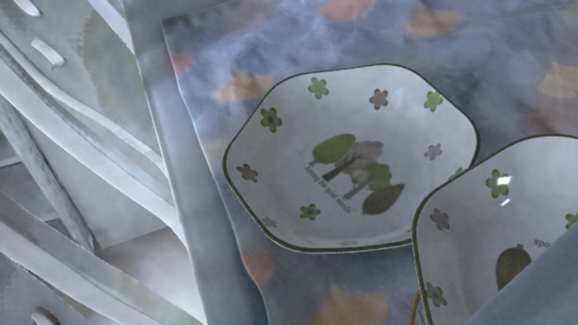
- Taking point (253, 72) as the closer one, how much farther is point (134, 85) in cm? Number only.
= 22.6
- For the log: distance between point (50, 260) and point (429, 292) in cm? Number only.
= 30.7
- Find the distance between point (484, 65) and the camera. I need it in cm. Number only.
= 67.3
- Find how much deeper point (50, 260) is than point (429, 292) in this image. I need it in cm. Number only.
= 14.4
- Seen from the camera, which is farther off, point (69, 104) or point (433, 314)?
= point (69, 104)
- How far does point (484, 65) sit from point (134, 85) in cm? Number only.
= 47.3
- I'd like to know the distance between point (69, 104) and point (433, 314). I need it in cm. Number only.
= 48.8
